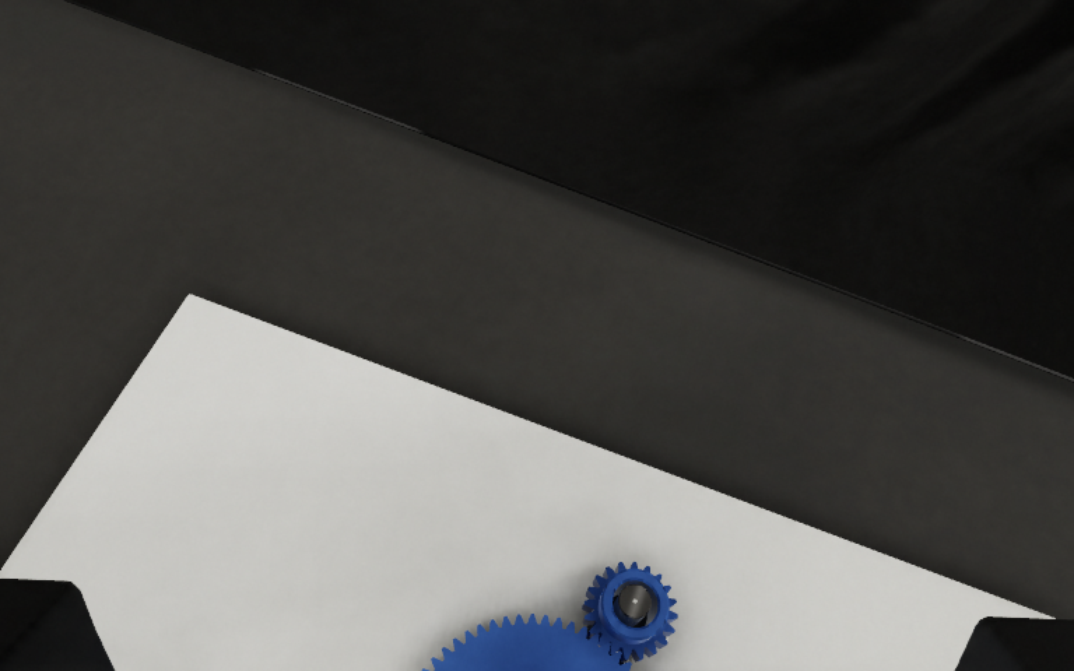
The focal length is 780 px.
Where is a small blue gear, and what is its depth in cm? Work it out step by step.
Pixel: (655, 638)
Edge pixels: (592, 587), (669, 635)
Span in the image = √((669 − 592)² + (635 − 587)²) = 91 px
True span ≈ 2.2 cm
Distance = focal length × true span / span in the image = 780 × 2.2 / 91 = 18.9 cm
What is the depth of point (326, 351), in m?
0.228
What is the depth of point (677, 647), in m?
0.192
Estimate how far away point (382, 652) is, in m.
0.192
